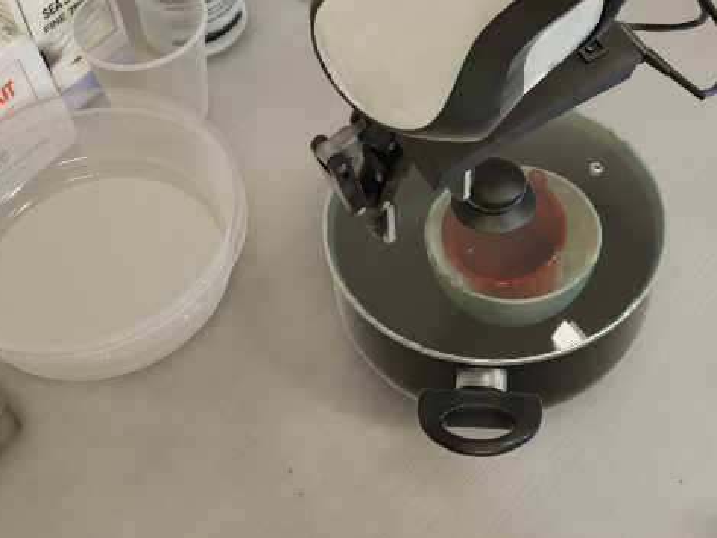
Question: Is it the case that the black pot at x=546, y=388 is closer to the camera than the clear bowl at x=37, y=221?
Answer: yes

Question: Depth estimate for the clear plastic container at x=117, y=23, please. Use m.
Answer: Roughly 1.093m.

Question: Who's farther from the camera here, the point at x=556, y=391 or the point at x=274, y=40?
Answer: The more distant is the point at x=274, y=40.

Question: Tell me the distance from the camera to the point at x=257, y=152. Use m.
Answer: The camera is 1.086m from the point at x=257, y=152.

